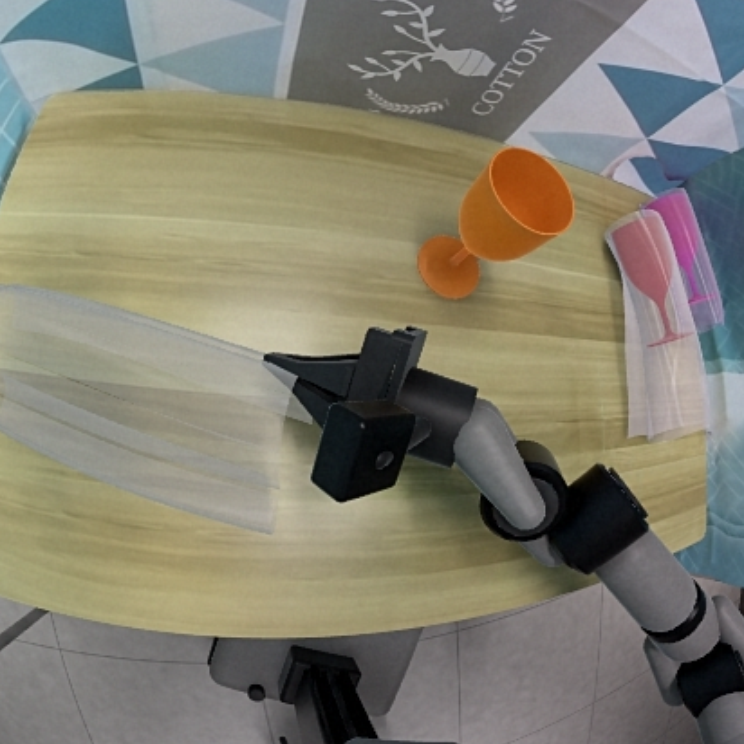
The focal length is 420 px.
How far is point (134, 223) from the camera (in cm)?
37.4
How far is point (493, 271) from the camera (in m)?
0.481
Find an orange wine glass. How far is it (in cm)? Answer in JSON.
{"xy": [531, 190], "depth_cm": 35.6}
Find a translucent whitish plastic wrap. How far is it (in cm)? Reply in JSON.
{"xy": [652, 327], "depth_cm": 48.0}
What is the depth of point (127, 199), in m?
0.377
